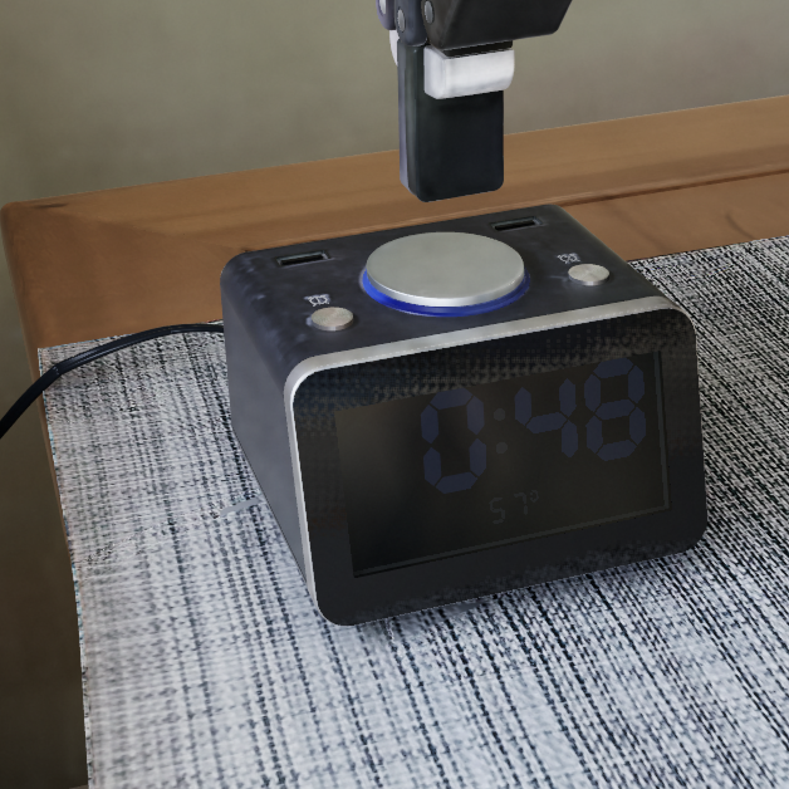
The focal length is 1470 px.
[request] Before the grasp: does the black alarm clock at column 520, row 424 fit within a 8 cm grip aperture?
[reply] No.
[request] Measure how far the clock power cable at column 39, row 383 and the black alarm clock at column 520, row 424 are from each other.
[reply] 17.5 cm.
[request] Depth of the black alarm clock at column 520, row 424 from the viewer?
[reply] 33.5 cm.
